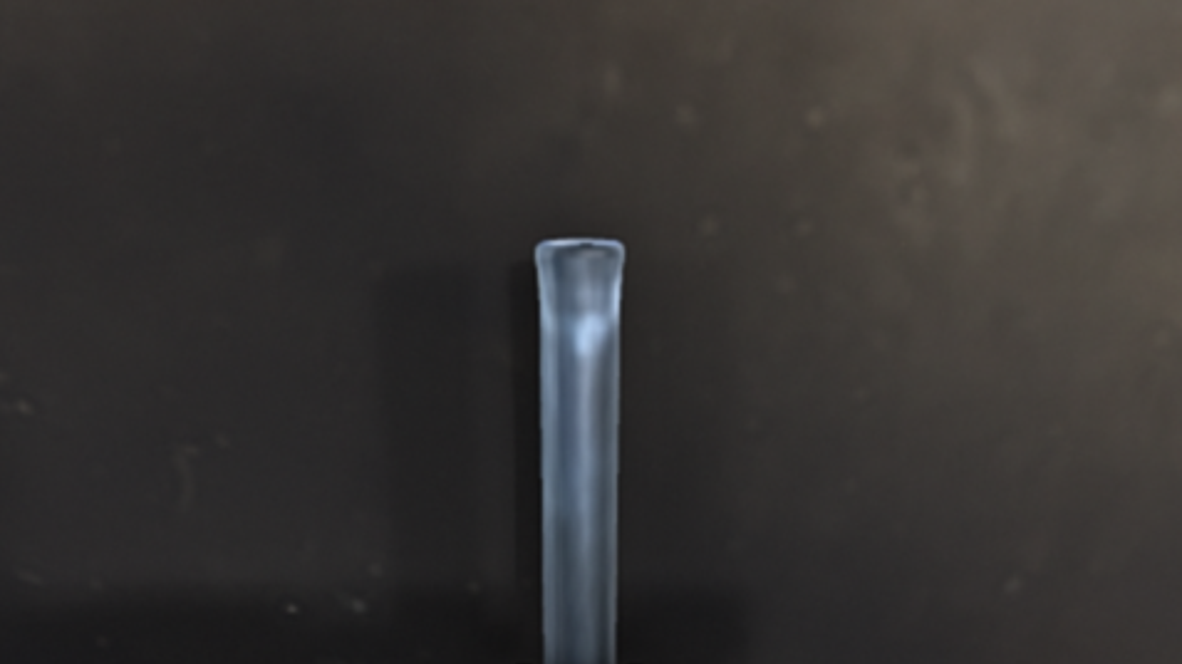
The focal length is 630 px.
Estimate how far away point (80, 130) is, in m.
0.142
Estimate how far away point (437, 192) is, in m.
0.144
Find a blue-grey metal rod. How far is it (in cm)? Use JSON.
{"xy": [566, 499], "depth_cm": 11.8}
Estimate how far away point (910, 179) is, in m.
0.143
